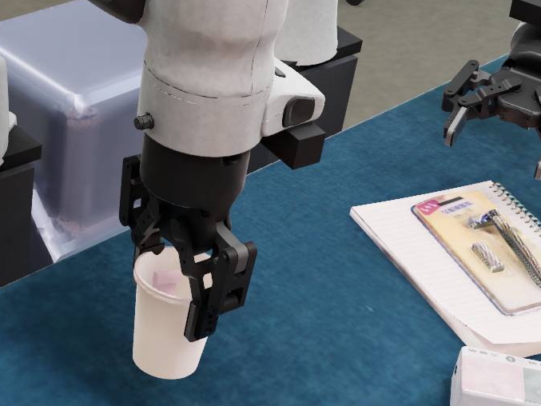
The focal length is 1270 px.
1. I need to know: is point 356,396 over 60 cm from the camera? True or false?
True.
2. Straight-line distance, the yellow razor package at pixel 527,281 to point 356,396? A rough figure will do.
About 25 cm, straight-line.
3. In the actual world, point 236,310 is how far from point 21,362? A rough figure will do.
It's about 20 cm.
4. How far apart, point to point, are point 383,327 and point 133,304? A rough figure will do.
That's roughly 23 cm.
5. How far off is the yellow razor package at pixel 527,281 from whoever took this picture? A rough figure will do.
That's 124 cm.
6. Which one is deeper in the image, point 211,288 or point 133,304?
Point 133,304, by depth.
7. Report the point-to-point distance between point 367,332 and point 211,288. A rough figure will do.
About 29 cm apart.
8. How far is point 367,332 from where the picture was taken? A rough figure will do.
Approximately 116 cm.
